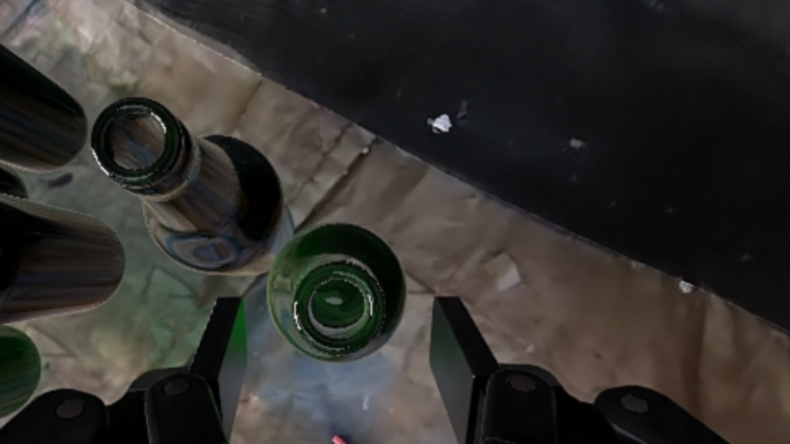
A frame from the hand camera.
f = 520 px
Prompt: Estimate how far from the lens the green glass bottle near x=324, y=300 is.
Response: 15.5 inches

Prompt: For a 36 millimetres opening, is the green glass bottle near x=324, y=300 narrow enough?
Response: no

